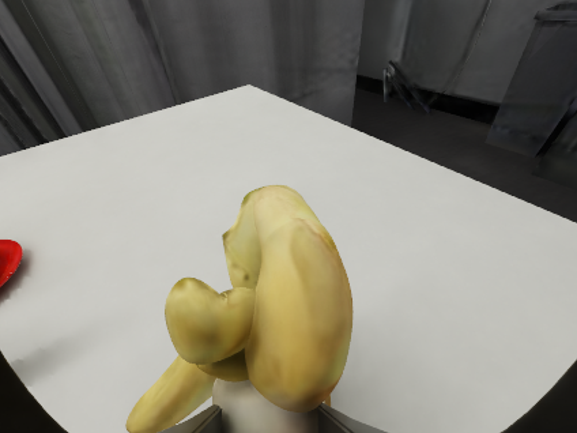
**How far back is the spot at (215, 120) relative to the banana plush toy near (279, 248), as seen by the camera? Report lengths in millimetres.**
394 mm

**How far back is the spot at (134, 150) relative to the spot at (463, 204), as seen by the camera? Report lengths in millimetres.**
126 mm

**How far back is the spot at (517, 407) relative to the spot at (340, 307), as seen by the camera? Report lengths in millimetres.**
75 mm

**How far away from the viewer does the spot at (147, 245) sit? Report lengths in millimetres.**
252 mm

